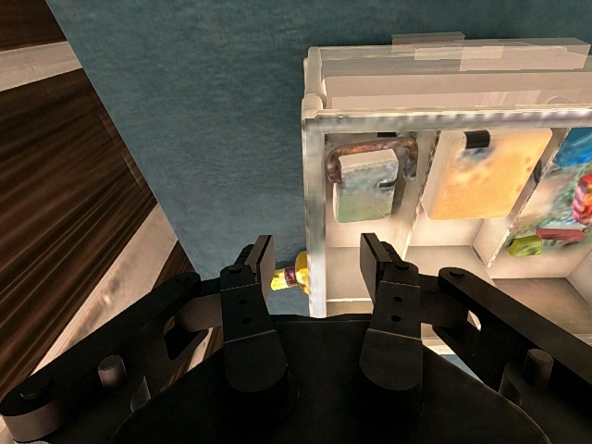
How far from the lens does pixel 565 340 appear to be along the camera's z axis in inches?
2.67

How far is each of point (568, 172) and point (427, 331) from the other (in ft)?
0.425

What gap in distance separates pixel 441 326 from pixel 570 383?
4.3 cm

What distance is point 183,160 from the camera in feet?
1.232

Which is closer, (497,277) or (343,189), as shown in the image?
(343,189)

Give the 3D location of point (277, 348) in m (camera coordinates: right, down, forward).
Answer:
(-0.004, 0.027, 0.061)

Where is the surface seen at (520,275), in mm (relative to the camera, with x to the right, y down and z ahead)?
(179, 43, 220)

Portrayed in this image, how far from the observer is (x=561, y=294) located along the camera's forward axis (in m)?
0.208

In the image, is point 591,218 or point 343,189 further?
point 591,218

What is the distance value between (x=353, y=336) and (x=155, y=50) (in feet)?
1.121

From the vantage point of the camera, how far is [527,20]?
268mm

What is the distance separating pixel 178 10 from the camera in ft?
0.909

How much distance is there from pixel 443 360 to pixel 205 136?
0.350 m

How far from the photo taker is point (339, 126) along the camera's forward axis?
4.80 inches

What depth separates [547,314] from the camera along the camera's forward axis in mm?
197

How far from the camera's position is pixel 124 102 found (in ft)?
1.091

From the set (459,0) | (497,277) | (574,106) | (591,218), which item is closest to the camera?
(574,106)
